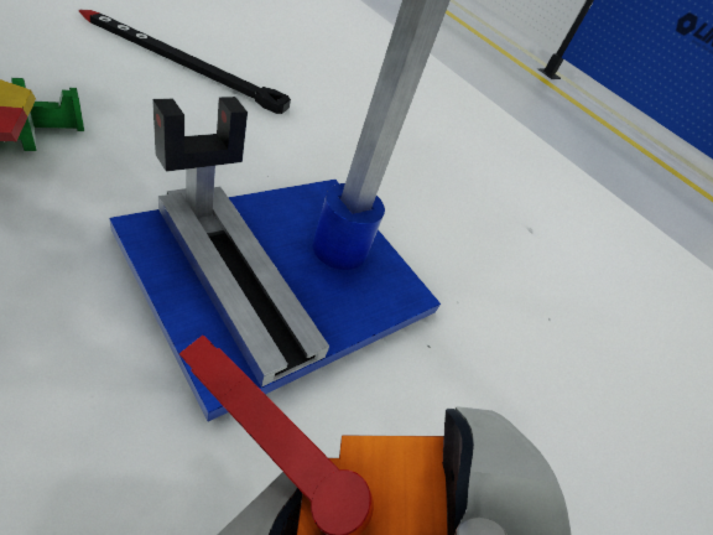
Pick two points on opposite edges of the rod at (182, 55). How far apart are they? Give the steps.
Physical size ≈ 19.3 cm
Edges: (89, 10), (289, 108)
Size in pixels = √((289 − 89)² + (108 − 10)²) = 223 px
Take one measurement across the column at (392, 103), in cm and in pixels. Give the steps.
Physical size ≈ 1.8 cm
Edges: (372, 96), (408, 109)
Size in pixels = √((408 − 372)² + (109 − 96)²) = 38 px
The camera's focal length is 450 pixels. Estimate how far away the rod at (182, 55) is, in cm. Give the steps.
Depth = focal length × physical size / size in pixels = 450 × 19.3 / 223 = 38.9 cm
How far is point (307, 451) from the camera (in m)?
0.095
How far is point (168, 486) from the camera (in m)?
0.183
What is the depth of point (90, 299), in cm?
22.4
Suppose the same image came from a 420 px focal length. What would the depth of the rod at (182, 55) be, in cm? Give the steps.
Depth = focal length × physical size / size in pixels = 420 × 19.3 / 223 = 36.3 cm
